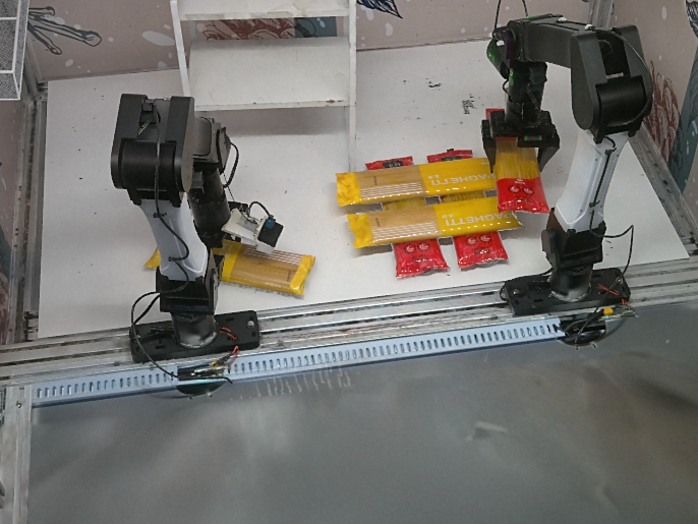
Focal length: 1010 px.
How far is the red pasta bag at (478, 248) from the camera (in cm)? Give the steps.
Physical size ≈ 8.4 cm
Edge pixels: (455, 252), (503, 244)
Size in the image = √((503 - 455)² + (252 - 244)²) = 49 px
Depth = focal length × physical size / size in the image = 1010 × 8.4 / 49 = 173.1 cm
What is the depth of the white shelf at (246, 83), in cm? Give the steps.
Physical size ≈ 29.1 cm
Edge pixels: (182, 83), (355, 83)
Size in the image = 355 - 182 = 173 px
Depth = focal length × physical size / size in the image = 1010 × 29.1 / 173 = 169.9 cm
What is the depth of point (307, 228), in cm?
177.7
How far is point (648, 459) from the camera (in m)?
1.484
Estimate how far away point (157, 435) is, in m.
1.499
